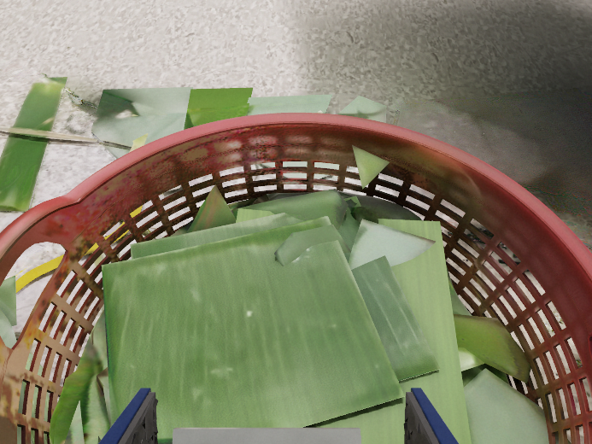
Straight-line distance, the dry fibre strip located at 43,133 to the yellow ribbon located at 36,271: 25.5 centimeters.
Looking at the red plastic basket located at 487,195 and the green leaf strip located at 16,162, the one further back is the green leaf strip.
The range from the camera to the dry fibre strip located at 43,133 is 76.2 centimeters.
